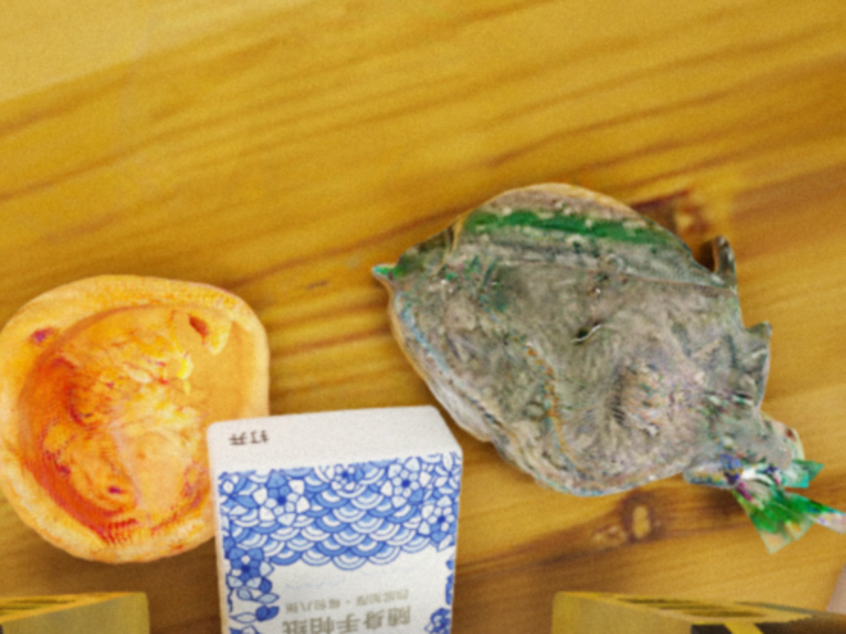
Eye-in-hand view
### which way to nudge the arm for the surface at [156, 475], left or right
left

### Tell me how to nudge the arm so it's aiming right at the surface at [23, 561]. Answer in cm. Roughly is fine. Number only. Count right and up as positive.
[-7, 1]

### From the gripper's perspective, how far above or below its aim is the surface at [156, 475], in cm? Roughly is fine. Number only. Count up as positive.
3

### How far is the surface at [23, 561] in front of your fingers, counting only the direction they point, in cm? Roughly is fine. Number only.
2

